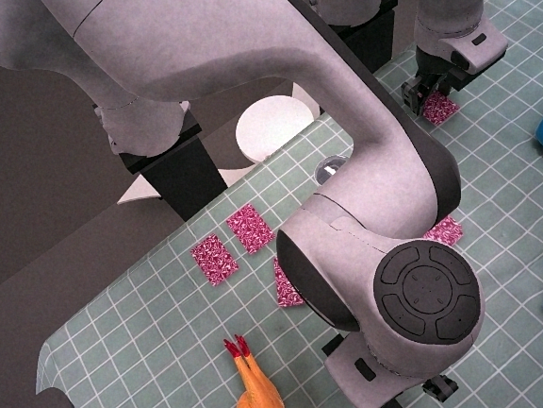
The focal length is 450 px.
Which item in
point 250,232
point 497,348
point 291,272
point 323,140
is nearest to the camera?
point 291,272

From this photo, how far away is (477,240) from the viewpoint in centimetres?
73.8

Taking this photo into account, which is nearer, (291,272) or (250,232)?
(291,272)

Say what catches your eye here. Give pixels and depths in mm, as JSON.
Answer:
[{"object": "pink card", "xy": [205, 250], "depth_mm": 818}, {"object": "orange rubber chicken", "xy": [255, 387], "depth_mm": 638}]

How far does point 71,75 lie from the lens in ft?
2.302

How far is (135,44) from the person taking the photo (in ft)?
0.911

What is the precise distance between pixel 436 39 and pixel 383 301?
1.571 ft

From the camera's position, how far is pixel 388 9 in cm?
97.7

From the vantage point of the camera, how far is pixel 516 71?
85.6cm

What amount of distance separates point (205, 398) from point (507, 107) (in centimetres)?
72.7

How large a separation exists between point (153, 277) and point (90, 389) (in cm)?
21.0

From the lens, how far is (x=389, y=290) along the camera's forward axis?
0.303 meters

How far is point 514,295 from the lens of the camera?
0.695m

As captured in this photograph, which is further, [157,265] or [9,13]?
[157,265]

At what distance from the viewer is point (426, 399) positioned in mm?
657

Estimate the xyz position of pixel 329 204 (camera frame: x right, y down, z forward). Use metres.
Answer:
(0.048, 0.000, 0.377)

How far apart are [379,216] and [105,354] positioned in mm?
607

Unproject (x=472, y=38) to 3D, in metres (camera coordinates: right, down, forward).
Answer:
(0.279, -0.229, 0.633)
